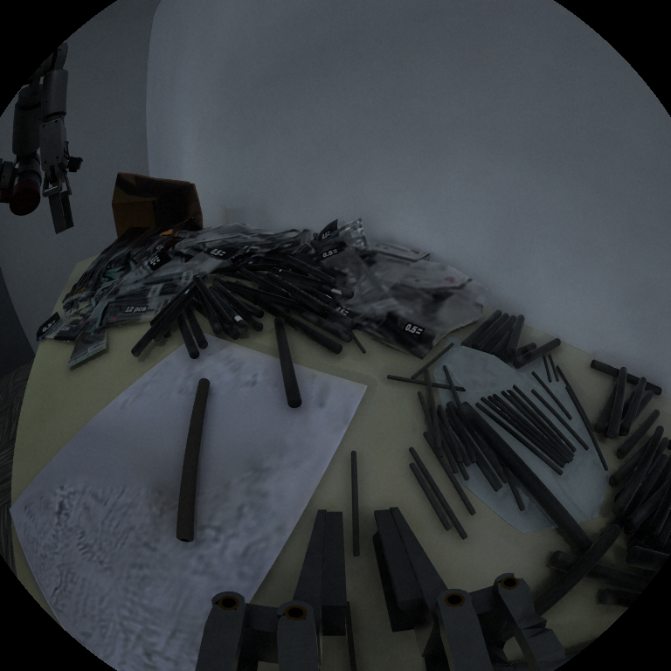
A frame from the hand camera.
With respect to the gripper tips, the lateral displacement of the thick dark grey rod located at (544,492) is 12.0 centimetres right.
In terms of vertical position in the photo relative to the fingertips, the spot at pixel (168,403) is further up.
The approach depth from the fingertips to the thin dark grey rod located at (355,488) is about 3.4 centimetres.
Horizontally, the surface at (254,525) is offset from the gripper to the left.
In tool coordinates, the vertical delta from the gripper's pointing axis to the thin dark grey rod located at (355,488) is 0.6 centimetres up.
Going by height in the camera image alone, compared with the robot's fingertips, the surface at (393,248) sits higher.
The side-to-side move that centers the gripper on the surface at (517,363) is 17.3 centimetres right.
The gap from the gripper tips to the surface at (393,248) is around 38.8 centimetres.
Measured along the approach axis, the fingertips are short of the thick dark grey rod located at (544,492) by 0.7 centimetres.
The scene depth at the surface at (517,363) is 23.6 centimetres.
